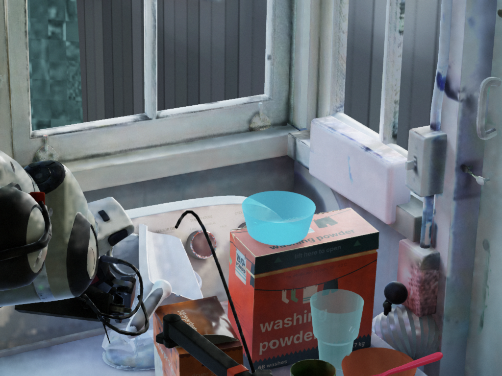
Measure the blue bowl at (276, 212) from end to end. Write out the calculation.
True span ≈ 10.8 cm
Endpoints: (244, 218), (312, 218)
Span in the image = 312 - 244 = 68 px
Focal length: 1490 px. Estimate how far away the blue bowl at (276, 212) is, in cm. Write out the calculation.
Depth = focal length · true span / span in the image = 1490 · 10.8 / 68 = 236.6 cm
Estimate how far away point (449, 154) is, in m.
2.50
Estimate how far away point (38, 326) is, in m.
2.50
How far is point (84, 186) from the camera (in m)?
2.79
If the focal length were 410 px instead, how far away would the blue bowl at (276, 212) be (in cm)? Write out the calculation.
Depth = focal length · true span / span in the image = 410 · 10.8 / 68 = 65.1 cm
